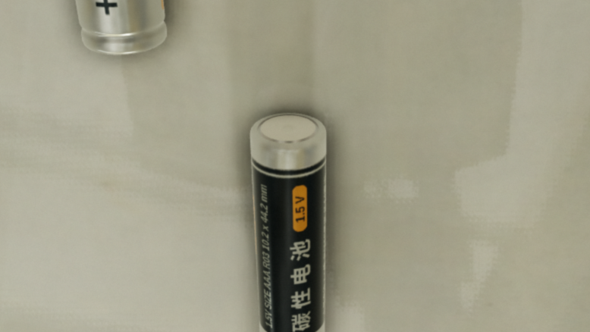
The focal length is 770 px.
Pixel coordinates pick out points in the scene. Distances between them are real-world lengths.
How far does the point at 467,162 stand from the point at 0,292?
0.076 metres

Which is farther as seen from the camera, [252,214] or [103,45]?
[252,214]

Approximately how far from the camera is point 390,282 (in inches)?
4.83

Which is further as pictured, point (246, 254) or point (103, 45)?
point (246, 254)

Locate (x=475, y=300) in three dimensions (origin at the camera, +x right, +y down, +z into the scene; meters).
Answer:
(0.029, 0.022, 0.124)

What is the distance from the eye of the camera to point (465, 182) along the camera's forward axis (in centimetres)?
11.3

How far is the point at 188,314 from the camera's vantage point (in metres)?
0.126

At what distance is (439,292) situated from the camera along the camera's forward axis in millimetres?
124

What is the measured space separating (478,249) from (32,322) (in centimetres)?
7.3

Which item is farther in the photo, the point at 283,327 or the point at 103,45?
the point at 283,327

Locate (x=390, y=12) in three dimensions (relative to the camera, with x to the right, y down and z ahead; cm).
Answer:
(1.2, -2.0, 10.0)

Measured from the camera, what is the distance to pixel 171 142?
4.34 inches

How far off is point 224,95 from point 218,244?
0.025 metres

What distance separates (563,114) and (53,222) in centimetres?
7.6

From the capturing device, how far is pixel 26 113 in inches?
4.26

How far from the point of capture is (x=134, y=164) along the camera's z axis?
0.112 meters

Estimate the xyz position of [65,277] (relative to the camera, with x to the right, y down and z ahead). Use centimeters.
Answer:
(-3.6, 1.8, 12.3)

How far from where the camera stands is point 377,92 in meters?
0.106

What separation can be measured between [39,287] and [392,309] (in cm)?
5.7

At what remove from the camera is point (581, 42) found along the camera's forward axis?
0.333 feet

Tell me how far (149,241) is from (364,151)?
3.6cm
